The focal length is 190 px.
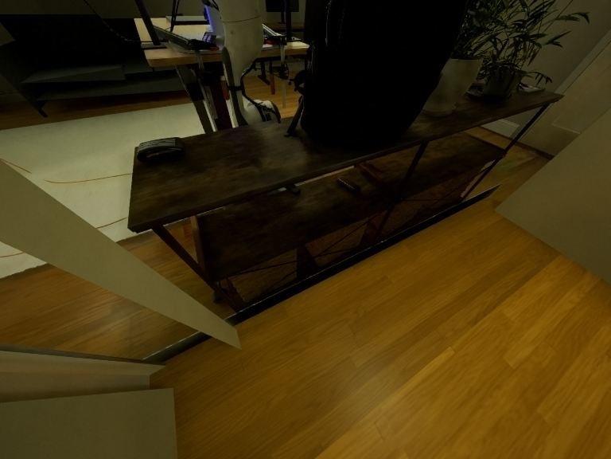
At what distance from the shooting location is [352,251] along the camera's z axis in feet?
3.684

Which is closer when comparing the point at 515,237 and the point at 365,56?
the point at 365,56

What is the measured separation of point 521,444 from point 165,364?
58.18 inches

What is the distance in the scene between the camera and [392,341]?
3.013 ft

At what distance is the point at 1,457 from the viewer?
316mm

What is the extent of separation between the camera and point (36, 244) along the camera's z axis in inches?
8.05

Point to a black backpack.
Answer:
[381, 74]

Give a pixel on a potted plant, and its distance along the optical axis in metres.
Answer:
(541, 13), 0.645 metres

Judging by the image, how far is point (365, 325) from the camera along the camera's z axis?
0.961m

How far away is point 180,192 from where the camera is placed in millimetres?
430

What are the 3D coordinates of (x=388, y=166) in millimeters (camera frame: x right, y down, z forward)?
(463, -352, 1035)

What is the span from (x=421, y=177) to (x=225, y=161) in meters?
0.948

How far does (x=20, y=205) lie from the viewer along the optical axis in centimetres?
20.3

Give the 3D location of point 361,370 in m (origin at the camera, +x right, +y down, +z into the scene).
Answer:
(0.255, 0.641, 0.844)

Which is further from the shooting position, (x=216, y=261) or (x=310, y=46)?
(x=216, y=261)

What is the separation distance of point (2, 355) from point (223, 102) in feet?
3.348

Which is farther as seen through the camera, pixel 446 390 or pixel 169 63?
pixel 446 390

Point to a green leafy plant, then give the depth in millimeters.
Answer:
(453, 86), 637 millimeters

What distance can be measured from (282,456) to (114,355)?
0.861 m

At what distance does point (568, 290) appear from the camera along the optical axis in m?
1.096
